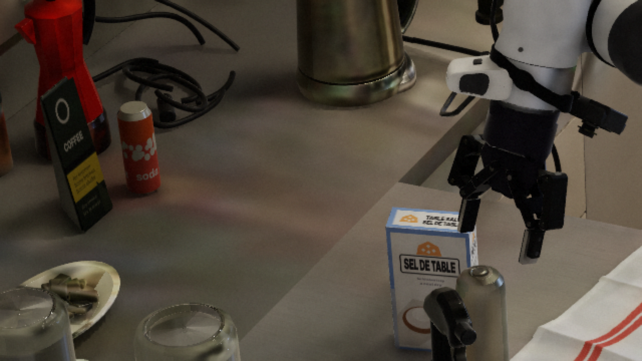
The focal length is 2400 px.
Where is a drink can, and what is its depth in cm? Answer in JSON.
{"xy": [139, 130], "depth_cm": 315.4}
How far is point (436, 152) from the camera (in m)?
3.271
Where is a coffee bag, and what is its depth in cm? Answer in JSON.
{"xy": [62, 136], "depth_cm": 308.2}
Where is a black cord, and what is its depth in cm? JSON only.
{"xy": [456, 48], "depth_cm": 344.8}
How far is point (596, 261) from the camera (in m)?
2.968
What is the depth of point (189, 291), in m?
2.986
